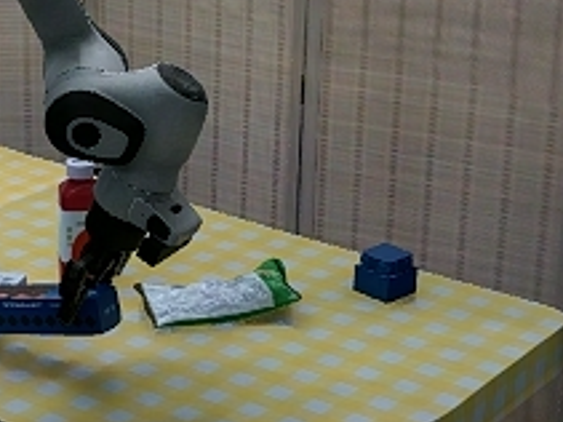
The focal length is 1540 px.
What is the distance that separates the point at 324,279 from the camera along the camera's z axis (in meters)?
2.21

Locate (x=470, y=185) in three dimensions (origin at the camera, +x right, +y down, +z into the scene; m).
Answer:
(0.321, -0.043, 2.631)

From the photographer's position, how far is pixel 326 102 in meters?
2.69

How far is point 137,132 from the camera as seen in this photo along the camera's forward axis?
5.595ft

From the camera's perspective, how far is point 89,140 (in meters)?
1.70

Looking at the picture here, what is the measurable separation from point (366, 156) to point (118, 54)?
95.5cm

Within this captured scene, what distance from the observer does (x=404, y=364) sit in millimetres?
1971

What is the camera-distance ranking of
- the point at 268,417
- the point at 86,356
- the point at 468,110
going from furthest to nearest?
1. the point at 468,110
2. the point at 86,356
3. the point at 268,417

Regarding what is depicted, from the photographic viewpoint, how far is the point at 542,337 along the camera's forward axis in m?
2.06

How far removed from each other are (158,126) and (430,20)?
3.150ft

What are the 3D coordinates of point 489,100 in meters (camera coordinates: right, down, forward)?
(0.345, -0.184, 2.570)

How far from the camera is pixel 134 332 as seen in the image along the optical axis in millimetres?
2028

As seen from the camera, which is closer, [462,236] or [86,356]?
[86,356]

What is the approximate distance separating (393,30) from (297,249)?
0.49 m

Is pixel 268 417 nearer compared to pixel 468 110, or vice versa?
pixel 268 417

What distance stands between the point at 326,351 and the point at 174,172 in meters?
0.37

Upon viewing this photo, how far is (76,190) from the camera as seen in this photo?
2069 millimetres
